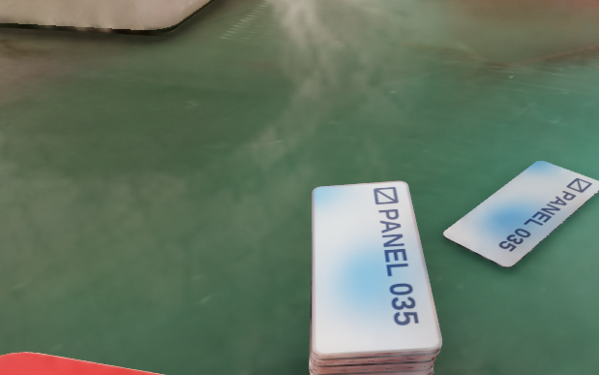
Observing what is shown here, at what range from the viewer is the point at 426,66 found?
0.456m

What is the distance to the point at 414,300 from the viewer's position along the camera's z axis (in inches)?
7.60

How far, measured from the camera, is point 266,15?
576 mm

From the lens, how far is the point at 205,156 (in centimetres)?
38.4

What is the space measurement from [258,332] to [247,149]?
0.484 ft

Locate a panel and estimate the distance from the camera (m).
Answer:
[514,225], 0.299 m

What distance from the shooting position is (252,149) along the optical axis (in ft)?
1.263

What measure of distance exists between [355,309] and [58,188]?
23.8cm

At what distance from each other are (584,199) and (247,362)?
0.178m

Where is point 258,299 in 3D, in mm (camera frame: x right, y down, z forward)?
(-17, 48, 279)

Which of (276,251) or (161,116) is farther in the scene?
(161,116)

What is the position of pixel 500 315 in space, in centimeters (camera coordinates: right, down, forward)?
(8.0, 5.1, 25.8)

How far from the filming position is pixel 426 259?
0.290 m

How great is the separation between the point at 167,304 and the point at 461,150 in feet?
0.593

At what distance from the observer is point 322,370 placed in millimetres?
187

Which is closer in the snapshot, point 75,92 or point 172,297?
point 172,297

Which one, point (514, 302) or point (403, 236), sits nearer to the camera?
point (403, 236)

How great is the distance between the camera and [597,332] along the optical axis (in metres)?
0.246
